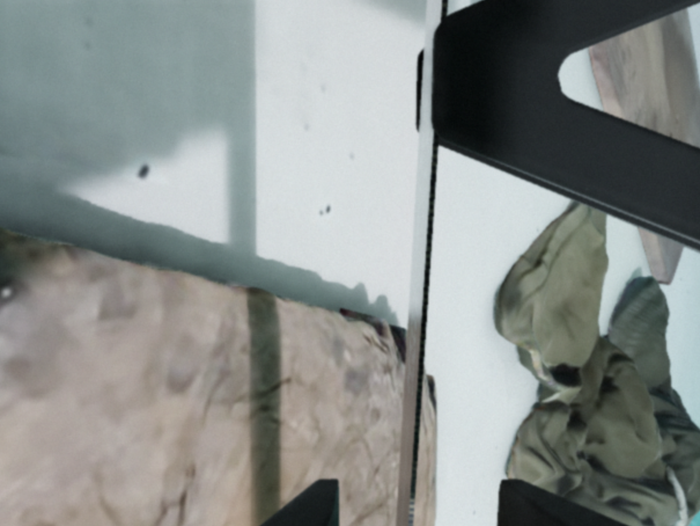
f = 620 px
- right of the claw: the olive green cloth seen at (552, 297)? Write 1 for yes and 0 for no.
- 1
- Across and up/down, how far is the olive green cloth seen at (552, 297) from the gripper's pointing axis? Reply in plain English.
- You'd move 11.1 cm to the right and 4.8 cm down.
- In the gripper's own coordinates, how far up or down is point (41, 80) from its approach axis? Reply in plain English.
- Roughly 6.4 cm up.
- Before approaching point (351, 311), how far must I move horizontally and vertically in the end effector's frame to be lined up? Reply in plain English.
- In the gripper frame, pointing the fingers straight at point (351, 311) calls for a shift of 1.1 cm to the left and 1.8 cm down.
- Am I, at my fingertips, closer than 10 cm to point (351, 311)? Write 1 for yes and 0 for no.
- 0
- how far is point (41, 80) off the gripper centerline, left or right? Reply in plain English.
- Probably 8.7 cm to the left.
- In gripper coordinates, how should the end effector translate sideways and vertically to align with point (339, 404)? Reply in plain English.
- The sideways and vertical offset from the gripper's axis to point (339, 404) is 1.4 cm to the left and 4.1 cm down.
